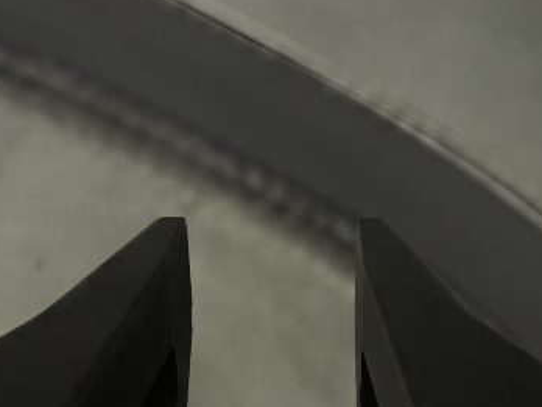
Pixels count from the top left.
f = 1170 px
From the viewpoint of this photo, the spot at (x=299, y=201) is 39.7 cm away.
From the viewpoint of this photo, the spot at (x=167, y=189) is 40.9 cm away.
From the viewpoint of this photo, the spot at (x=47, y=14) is 37.3 cm away.
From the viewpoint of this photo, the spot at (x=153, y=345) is 10.2 cm away.
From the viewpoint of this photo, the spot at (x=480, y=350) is 8.3 cm away.
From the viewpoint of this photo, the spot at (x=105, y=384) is 8.4 cm away.
